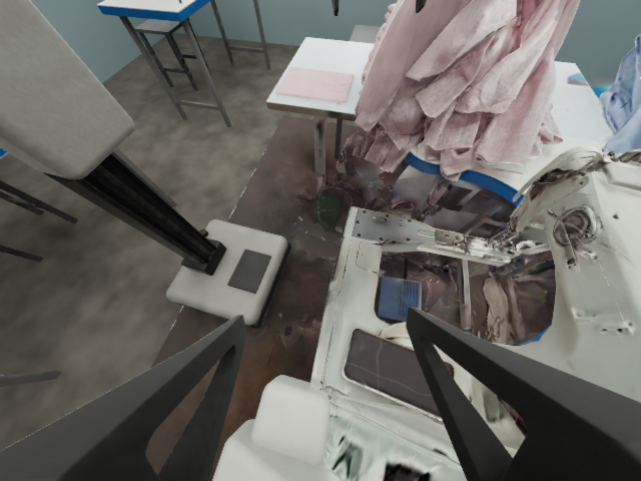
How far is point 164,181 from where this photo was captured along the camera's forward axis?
5.043 feet

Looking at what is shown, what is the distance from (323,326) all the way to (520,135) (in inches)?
25.98

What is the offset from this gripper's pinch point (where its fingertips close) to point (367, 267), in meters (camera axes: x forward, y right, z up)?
(0.305, 0.093, -0.011)

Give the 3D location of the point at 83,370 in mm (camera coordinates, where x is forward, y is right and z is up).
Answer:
(991, -1169, -640)

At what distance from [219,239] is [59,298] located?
1010 millimetres

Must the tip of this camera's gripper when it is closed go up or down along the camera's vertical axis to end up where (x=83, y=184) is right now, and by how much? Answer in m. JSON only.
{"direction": "up", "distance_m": 0.171}

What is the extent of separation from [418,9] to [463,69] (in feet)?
1.34

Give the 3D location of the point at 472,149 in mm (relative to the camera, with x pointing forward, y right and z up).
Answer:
(540, 408, 244)

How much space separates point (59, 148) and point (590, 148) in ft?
2.41

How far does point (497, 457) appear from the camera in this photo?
7.0 cm

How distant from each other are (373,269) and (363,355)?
0.527ft

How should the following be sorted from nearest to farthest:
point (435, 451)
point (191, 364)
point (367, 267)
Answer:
point (191, 364) → point (435, 451) → point (367, 267)

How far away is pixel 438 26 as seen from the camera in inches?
19.40

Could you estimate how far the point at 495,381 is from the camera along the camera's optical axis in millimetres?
59

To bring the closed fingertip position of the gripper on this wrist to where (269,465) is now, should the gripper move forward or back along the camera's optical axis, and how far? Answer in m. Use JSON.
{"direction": "forward", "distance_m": 0.118}

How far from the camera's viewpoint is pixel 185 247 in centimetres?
77.7

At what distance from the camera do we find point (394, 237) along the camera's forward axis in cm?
44.5

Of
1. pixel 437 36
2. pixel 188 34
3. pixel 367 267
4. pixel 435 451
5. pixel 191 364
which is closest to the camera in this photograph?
pixel 191 364

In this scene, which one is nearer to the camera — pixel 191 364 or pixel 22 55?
pixel 191 364

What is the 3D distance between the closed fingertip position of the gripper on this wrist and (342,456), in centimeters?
26.6

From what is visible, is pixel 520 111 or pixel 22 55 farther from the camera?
pixel 520 111

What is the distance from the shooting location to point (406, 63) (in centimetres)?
54.8

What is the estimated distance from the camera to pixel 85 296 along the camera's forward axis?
45.40 inches

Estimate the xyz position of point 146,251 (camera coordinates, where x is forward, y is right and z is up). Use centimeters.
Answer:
(127.8, -110.6, -6.7)

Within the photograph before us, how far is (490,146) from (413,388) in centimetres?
60.7

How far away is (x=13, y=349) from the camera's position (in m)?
1.03
